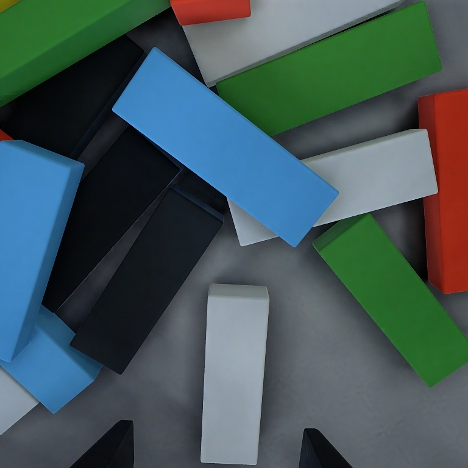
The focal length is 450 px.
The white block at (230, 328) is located 2.9 centimeters from the end effector's fingertips.
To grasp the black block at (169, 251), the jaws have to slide left.
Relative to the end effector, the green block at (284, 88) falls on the right.
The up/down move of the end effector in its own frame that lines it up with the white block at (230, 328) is 1.7 centimeters up.
